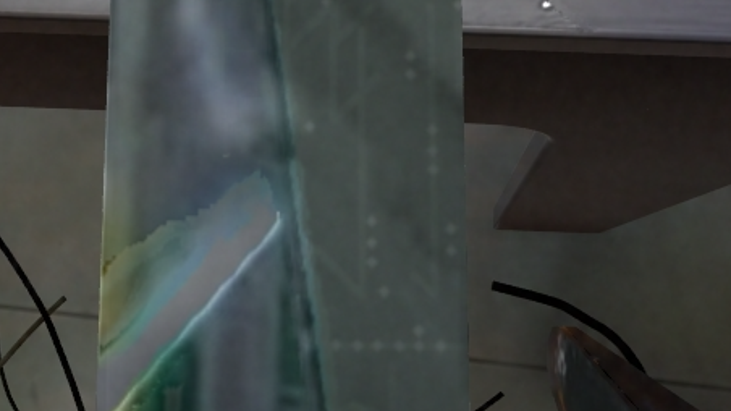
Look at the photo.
point 634,117 z distance from camera: 297 mm
point 269,0 z-depth: 116 mm
sensor-to-point 652,65 distance: 243 mm
Euclidean distance point 232,39 to point 652,65: 158 mm
camera depth of point 615,347: 594 mm
range to point 232,39: 115 mm
which nearer point 322,60 vs point 657,49: Point 322,60
